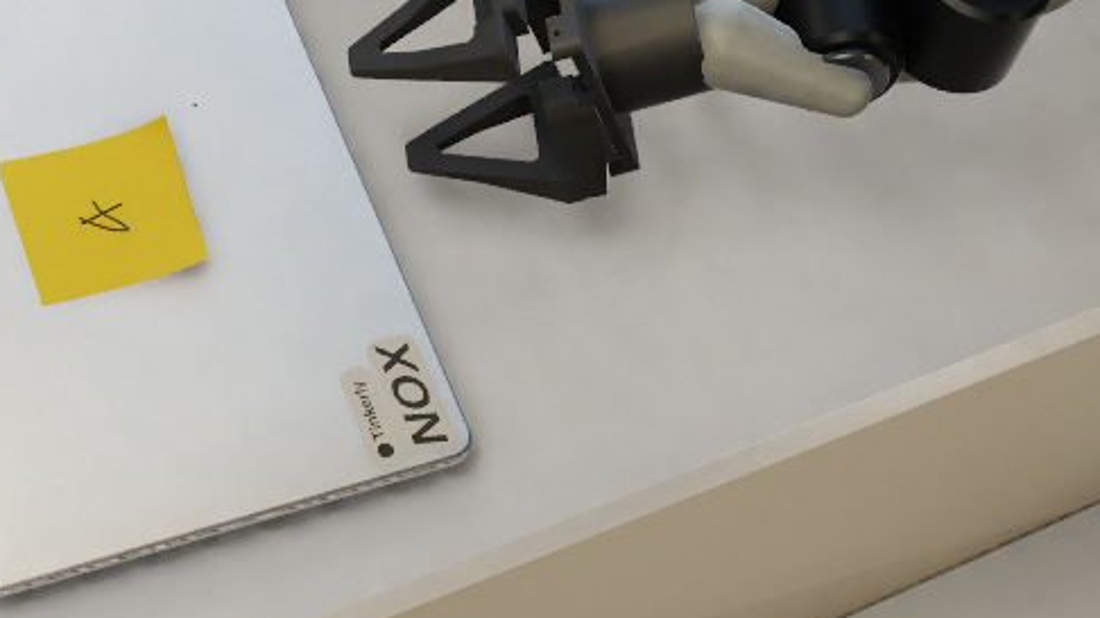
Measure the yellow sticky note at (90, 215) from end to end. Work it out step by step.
Actual size ~ 7.4 cm
Edges: (20, 237), (185, 187)
Apparent size = sqrt((185 - 20)**2 + (237 - 187)**2) = 172 px
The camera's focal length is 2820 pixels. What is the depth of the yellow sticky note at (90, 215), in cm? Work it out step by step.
Depth = focal length * actual size / apparent size = 2820 * 7.4 / 172 = 121.3 cm
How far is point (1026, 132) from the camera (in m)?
1.376
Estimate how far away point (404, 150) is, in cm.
130.7
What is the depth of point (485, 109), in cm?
127.0
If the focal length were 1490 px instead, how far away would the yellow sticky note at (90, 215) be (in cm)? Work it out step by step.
Depth = focal length * actual size / apparent size = 1490 * 7.4 / 172 = 64.1 cm
